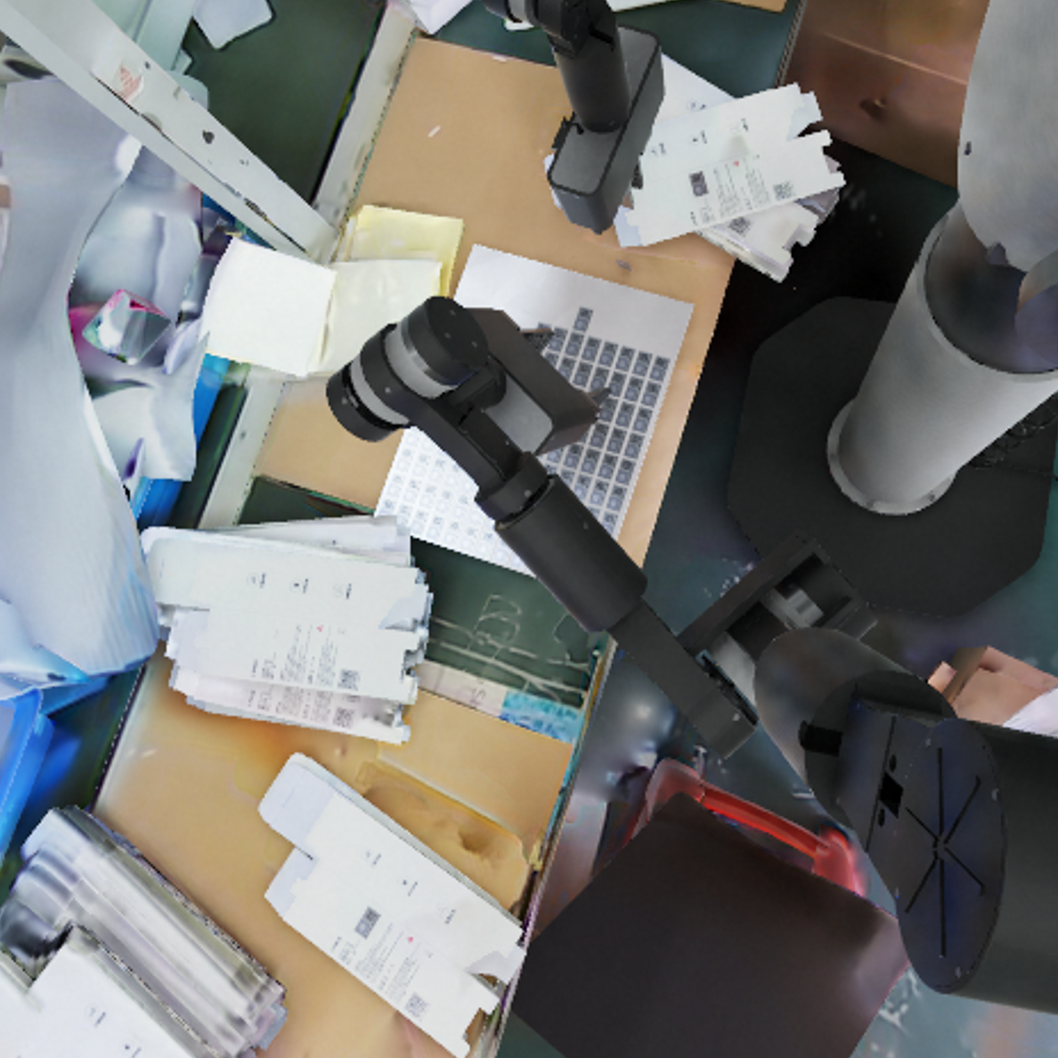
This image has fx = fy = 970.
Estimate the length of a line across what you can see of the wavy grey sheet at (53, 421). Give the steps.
Actual size ≈ 58.2 cm
Endpoints: (41, 80), (63, 658)
Size in the image = sqrt((63 - 41)^2 + (658 - 80)^2) = 578 px
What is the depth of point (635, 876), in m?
1.19
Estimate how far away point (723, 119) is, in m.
0.98
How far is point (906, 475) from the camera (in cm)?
131.7
